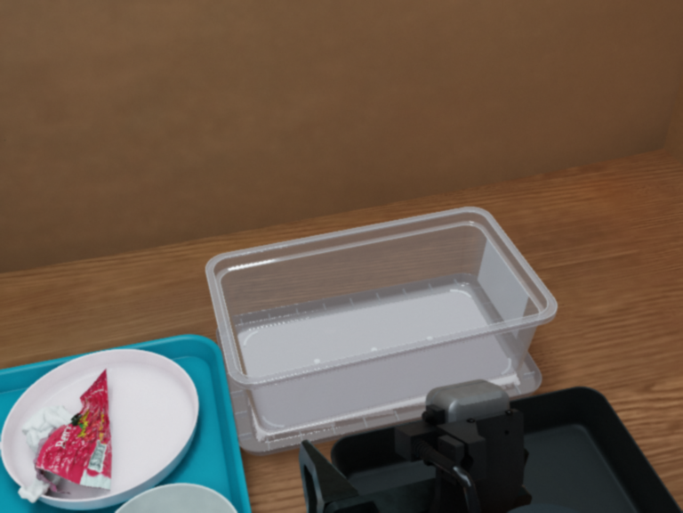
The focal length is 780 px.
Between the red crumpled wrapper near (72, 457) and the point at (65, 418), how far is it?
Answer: approx. 0.051 m
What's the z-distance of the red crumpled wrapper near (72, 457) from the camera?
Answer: approx. 0.685 m
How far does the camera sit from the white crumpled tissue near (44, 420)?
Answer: approx. 0.722 m
